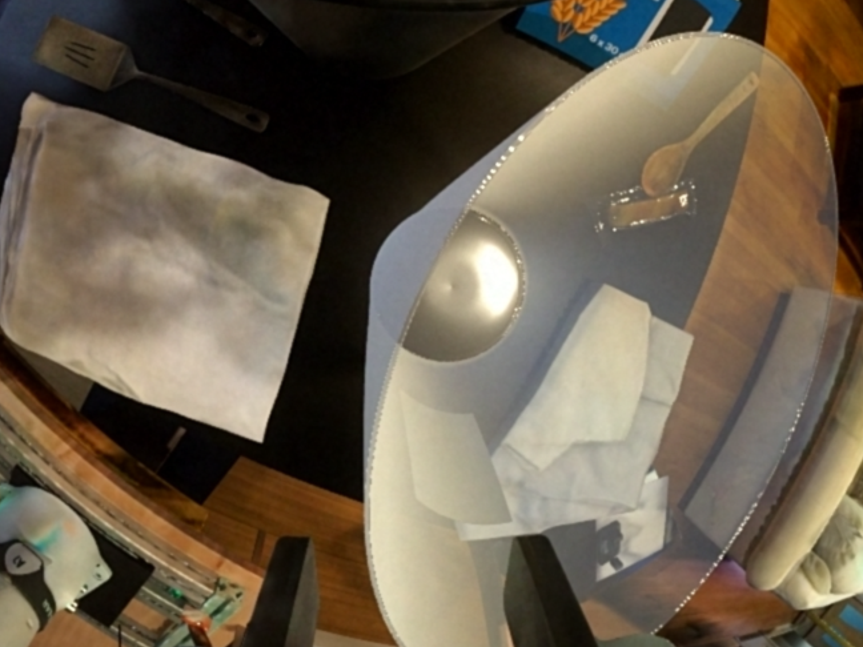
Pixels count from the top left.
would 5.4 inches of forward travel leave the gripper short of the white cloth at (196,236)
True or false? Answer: true
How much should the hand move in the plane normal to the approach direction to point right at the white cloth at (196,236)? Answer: 7 inches to the left, then 2 inches up
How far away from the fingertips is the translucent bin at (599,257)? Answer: ~11 inches
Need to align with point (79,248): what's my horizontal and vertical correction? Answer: 12 inches to the left, then 2 inches up
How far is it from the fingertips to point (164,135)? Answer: ~17 inches
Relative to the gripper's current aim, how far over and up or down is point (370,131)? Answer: 1 inch to the left, then 6 inches up
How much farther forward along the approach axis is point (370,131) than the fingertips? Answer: ~14 inches
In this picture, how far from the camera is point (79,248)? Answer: ~14 inches
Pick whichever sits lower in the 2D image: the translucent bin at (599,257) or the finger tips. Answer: the finger tips
